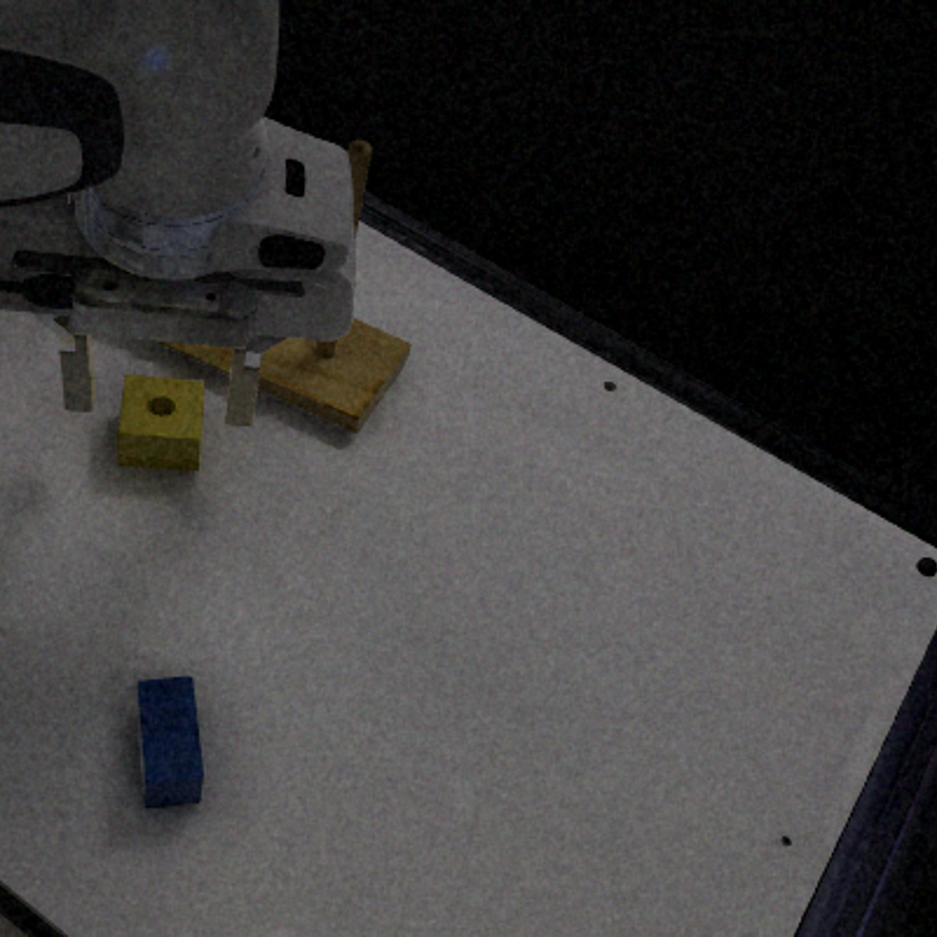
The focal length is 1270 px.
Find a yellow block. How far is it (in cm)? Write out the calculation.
Pixel: (172, 441)
Edge pixels: (119, 414), (201, 420)
Apparent span = √((201 - 119)² + (420 - 414)²) = 82 px
Real span ≈ 4.9 cm
Depth = focal length · real span / apparent span = 1270 · 4.9 / 82 = 75.9 cm
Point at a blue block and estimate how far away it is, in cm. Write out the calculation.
Pixel: (176, 741)
Edge pixels: (164, 677), (175, 805)
Apparent span = √((175 - 164)² + (805 - 677)²) = 128 px
Real span ≈ 6.6 cm
Depth = focal length · real span / apparent span = 1270 · 6.6 / 128 = 65.5 cm
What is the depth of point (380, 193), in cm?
116.5
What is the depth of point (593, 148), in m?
1.056
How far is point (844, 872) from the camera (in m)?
0.703
